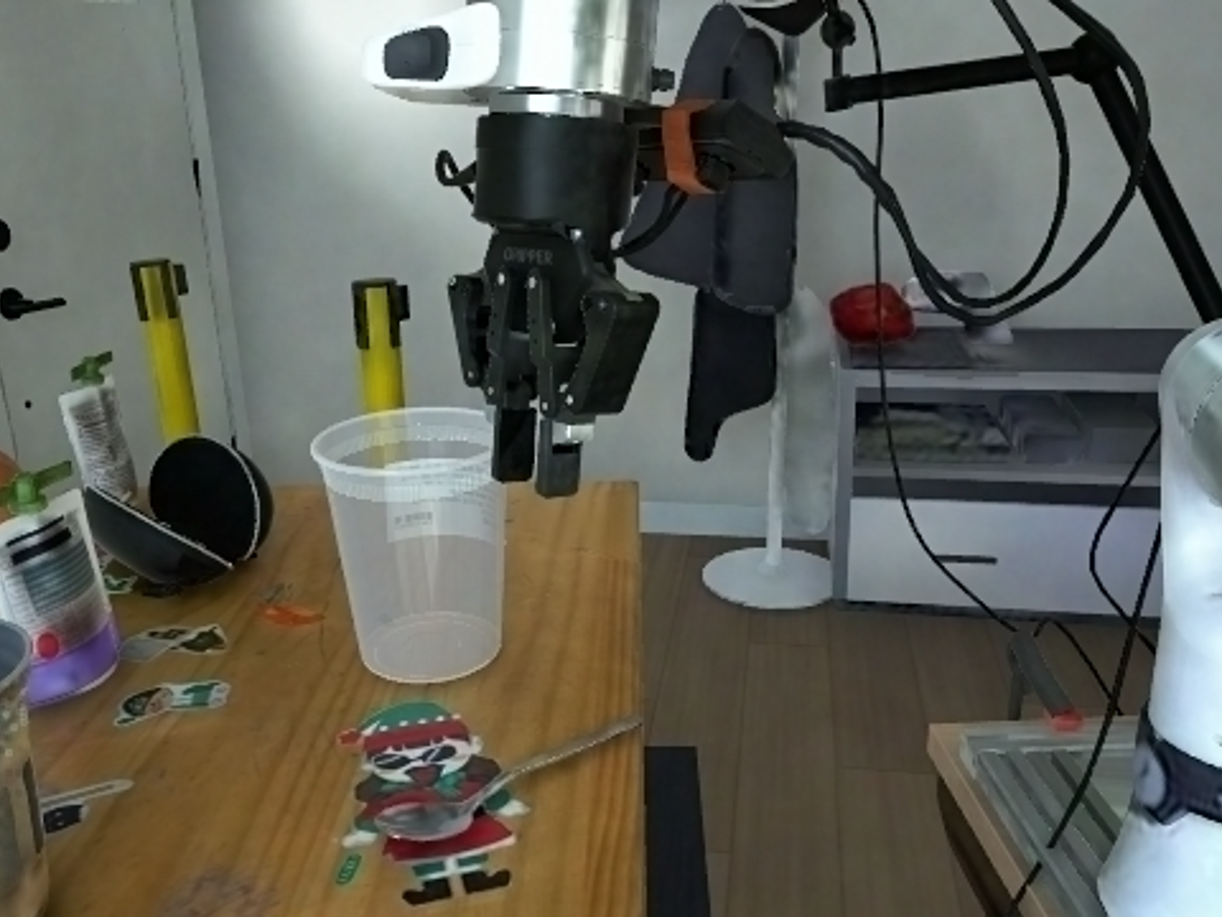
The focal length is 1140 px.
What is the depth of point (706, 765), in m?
2.17
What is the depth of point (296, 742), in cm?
61.3
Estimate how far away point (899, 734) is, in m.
2.25
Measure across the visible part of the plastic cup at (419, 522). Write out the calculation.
Actual size ≈ 17.0 cm
Edge pixels: (395, 410), (454, 679)
Size in the image = √((454 − 395)² + (679 − 410)²) = 275 px
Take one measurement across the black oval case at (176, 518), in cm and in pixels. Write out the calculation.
Actual size ≈ 12.0 cm
Edge pixels: (107, 552), (263, 476)
Size in the image = √((263 − 107)² + (552 − 476)²) = 174 px
